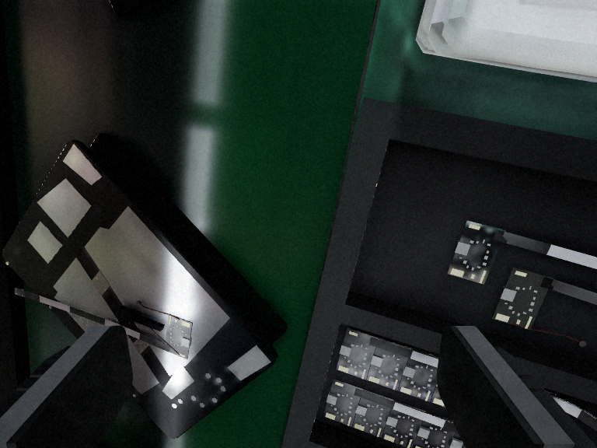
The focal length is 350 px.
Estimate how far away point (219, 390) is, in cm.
29.4
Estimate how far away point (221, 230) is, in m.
0.294
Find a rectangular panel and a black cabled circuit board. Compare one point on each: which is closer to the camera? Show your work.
Rectangular panel: pixel (97, 267), depth ≈ 29.7 cm
Black cabled circuit board: pixel (476, 250), depth ≈ 21.3 cm
Comparison: 21.3 < 29.7
Closer: black cabled circuit board
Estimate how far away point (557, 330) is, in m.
0.213
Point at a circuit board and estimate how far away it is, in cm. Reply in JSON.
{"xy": [513, 296], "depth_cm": 21.2}
